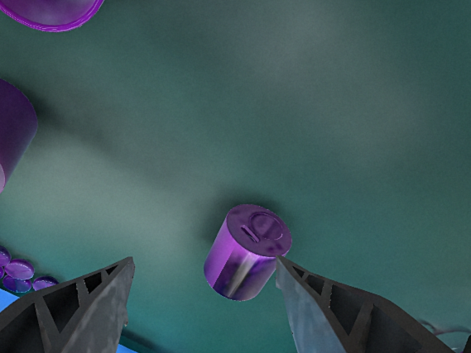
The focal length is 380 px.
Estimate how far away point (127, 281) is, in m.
0.111
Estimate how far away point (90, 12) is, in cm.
7.9
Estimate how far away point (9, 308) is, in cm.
7.7
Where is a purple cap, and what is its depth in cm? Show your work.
Location: (248, 269)
Opposite edges: (217, 292), (271, 211)
Apparent size = sqrt((271 - 217)^2 + (292 - 211)^2) = 97 px
Actual size ≈ 4.0 cm
Depth = focal length * actual size / apparent size = 380 * 4.0 / 97 = 15.7 cm
